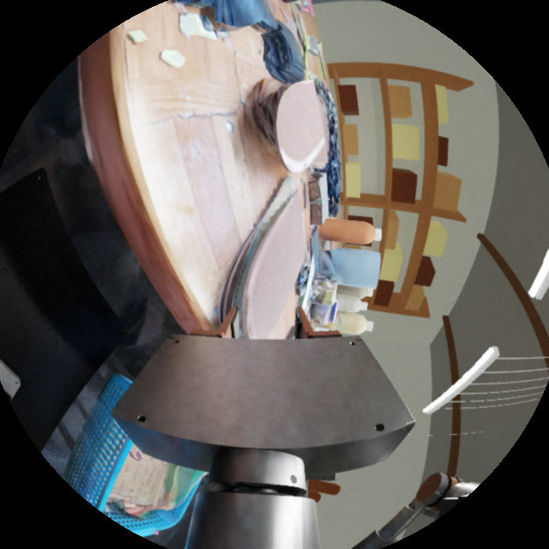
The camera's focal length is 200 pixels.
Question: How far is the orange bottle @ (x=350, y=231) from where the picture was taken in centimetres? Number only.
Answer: 60.0

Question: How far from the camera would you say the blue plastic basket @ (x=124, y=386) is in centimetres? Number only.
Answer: 28.1

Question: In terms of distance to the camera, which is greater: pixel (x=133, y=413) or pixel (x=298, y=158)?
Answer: pixel (x=298, y=158)

